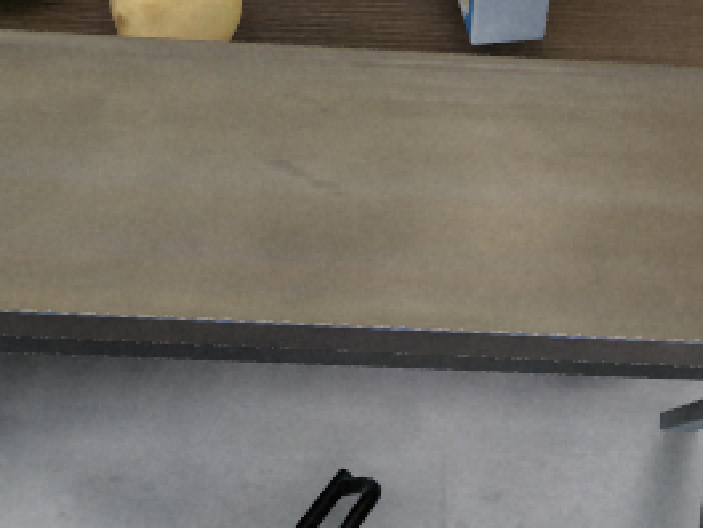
distance camera to point column 533, row 478 = 1.73 meters
point column 360, row 142 depth (from camera) = 0.81 meters
depth of point column 9, row 1 = 1.06 meters
measured depth of point column 443, row 396 = 1.79 meters
point column 565, row 70 depth value = 0.84 meters
direct distance point column 653, row 430–point column 121, row 220 = 1.06 meters
farther object (point column 121, row 220 | point column 653, row 430) = point column 653, row 430
point-to-point distance point column 565, row 70–point column 443, row 396 = 0.97 meters
